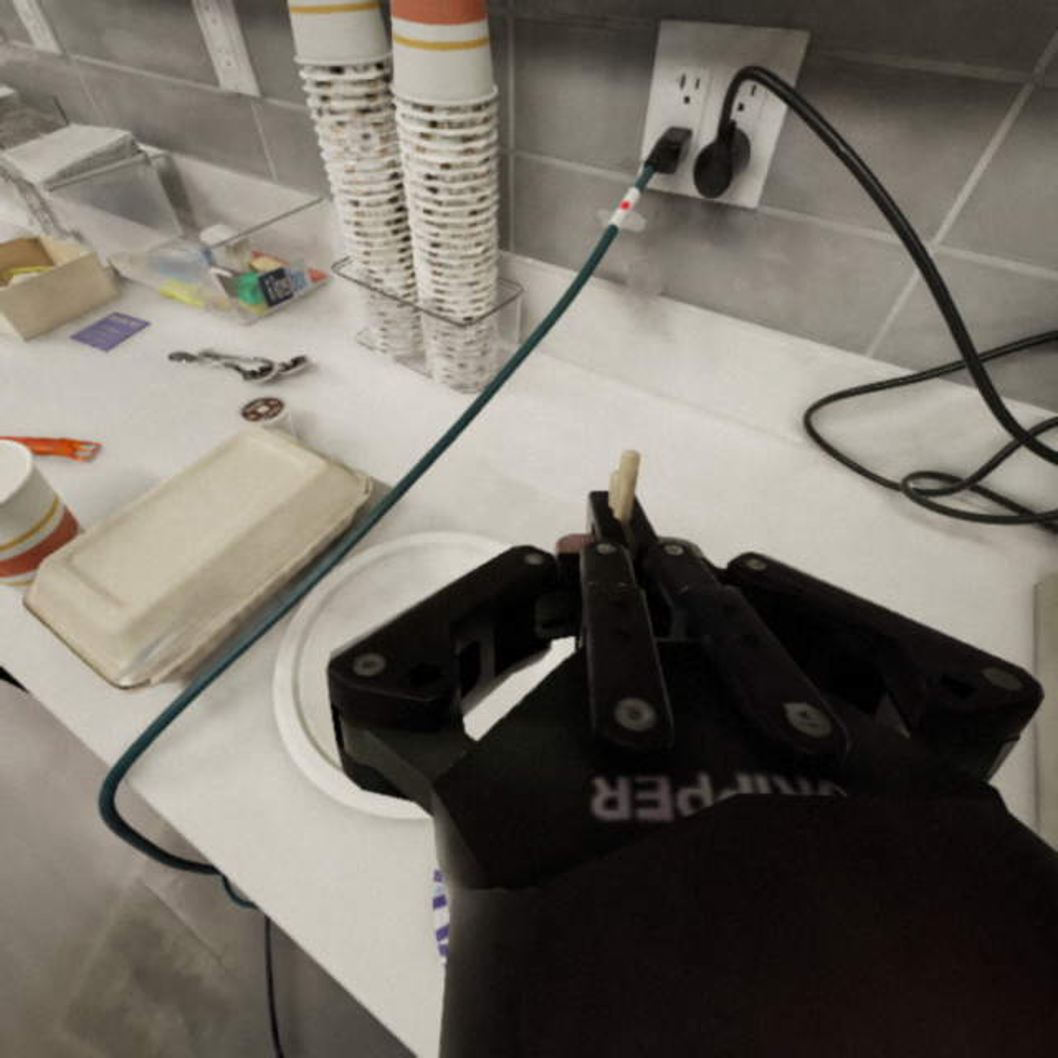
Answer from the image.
Query: distance from camera to the beige takeout container? No need to be exact. Don't use digits.
Result: fourteen inches
Query: Does the beige takeout container have a width larger than 10 inches? Write 1 for yes and 0 for no.
Result: 0
Query: What distance is there between the wooden stirrer at (620, 501) and the clear plastic bin at (141, 222)? No need to be exact. Don't use digits.
Result: forty inches
Query: I'm trying to figure out if the clear plastic bin at (141, 222) or the wooden stirrer at (620, 501) is closer to the camera. Which?
Result: the wooden stirrer
